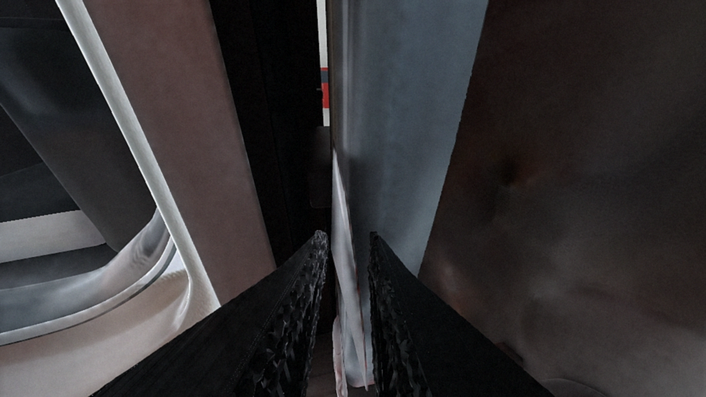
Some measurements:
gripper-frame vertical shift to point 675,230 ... 92mm down
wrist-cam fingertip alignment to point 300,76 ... 98mm to the left; 57mm up
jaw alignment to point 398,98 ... 19mm to the right; 60mm up
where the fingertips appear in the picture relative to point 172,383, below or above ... above
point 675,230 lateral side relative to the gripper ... right
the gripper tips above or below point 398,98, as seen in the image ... below
